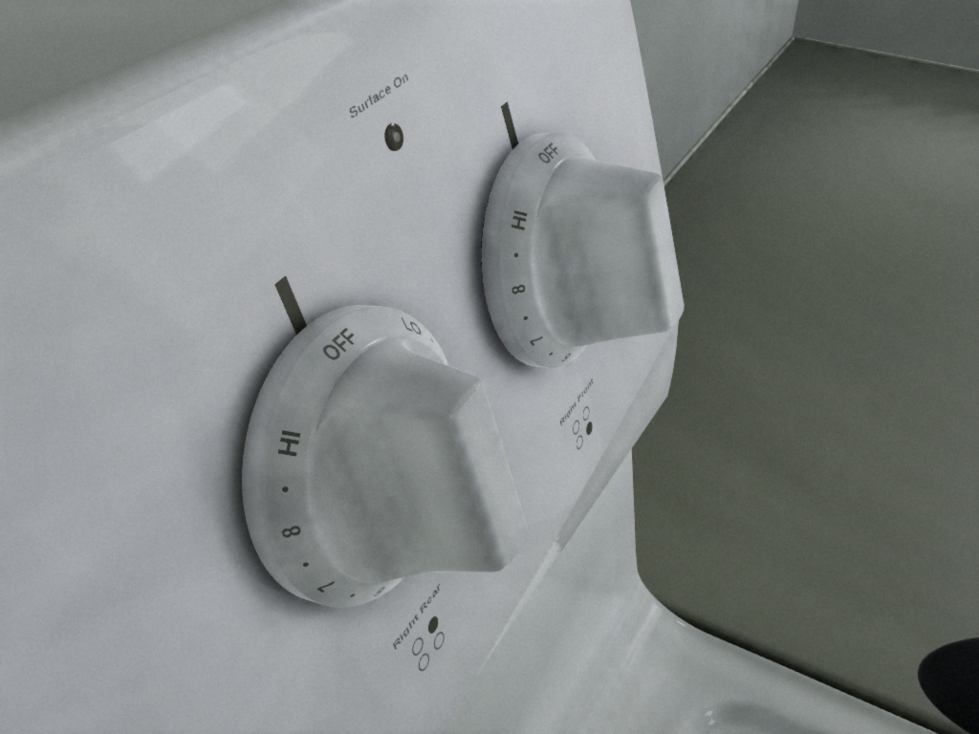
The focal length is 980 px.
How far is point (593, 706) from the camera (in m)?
0.35
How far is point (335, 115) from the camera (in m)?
0.16
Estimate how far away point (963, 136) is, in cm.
70.1
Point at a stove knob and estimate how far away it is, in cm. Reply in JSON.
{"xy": [389, 438], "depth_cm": 15.2}
